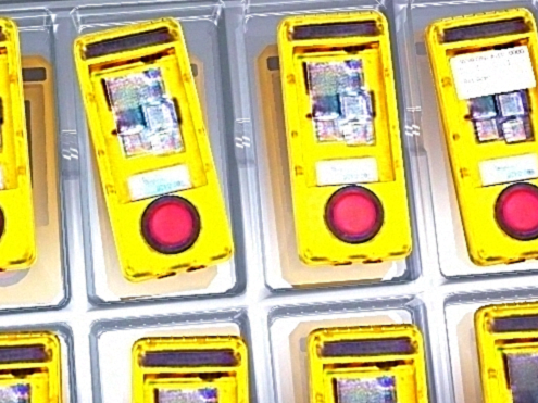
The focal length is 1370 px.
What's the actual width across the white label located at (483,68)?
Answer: 0.9 inches
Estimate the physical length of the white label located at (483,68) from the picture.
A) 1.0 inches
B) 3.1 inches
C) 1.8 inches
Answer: C)
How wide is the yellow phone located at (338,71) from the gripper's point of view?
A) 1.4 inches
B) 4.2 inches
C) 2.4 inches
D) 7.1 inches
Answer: C)
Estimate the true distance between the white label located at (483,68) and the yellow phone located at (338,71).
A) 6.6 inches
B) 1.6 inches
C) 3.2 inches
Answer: C)
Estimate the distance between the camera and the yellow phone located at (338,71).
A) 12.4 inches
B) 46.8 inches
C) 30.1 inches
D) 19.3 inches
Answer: C)
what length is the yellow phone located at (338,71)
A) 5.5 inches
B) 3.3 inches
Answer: A)
